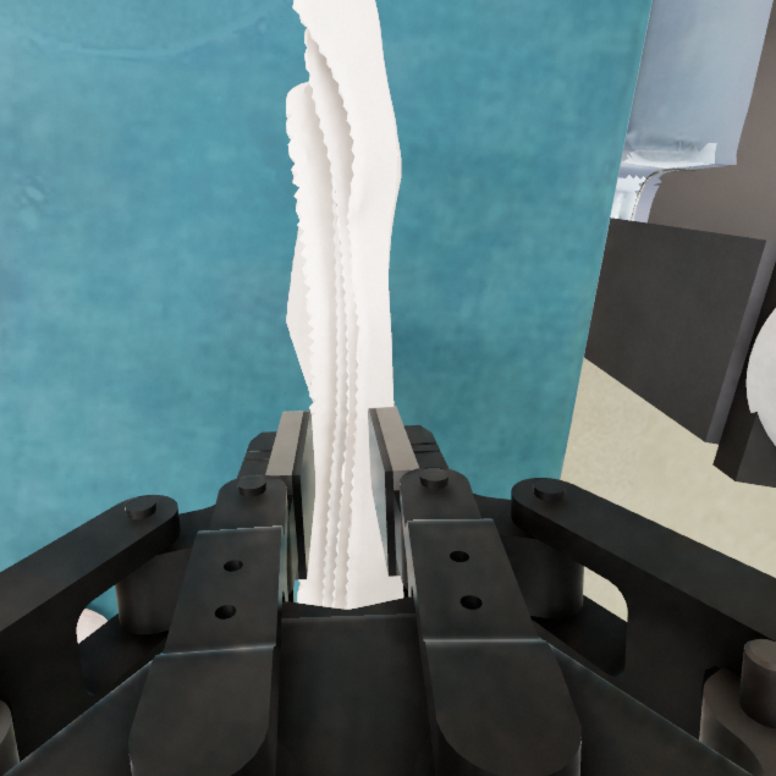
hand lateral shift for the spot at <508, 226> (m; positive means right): 0.11
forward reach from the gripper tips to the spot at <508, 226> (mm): 272
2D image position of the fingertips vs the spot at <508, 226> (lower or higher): lower
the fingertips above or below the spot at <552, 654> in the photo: above
